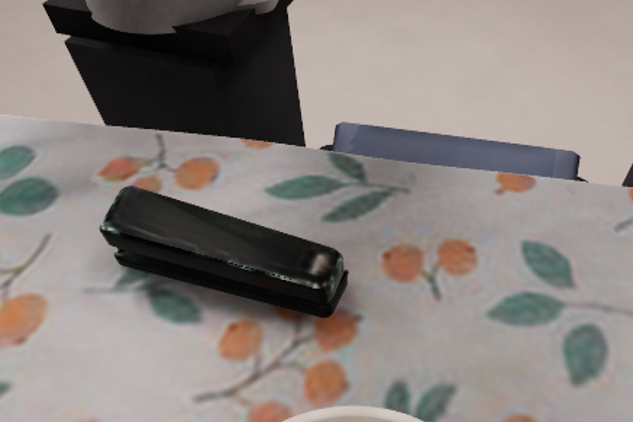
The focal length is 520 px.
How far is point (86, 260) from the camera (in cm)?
28.1
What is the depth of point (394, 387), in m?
0.234
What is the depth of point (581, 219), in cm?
30.0
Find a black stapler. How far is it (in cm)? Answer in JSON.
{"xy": [213, 264], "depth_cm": 23.9}
